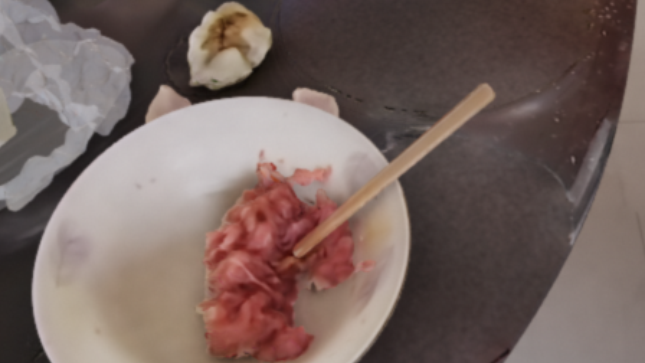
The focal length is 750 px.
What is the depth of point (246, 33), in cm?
48.9
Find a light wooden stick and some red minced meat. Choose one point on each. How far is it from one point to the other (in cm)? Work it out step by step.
Light wooden stick: at (403, 163), depth ≈ 35.3 cm
Red minced meat: at (239, 323), depth ≈ 35.5 cm
Difference across the image ≈ 10.8 cm
Depth difference = 35.5 - 35.3 = 0.2 cm
Distance = sqrt(difference across the image^2 + depth difference^2) = sqrt(10.8^2 + 0.2^2) = 10.8 cm
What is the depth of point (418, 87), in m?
0.47
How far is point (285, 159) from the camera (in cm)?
40.2
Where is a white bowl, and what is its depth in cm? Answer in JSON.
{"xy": [91, 268], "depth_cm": 37.1}
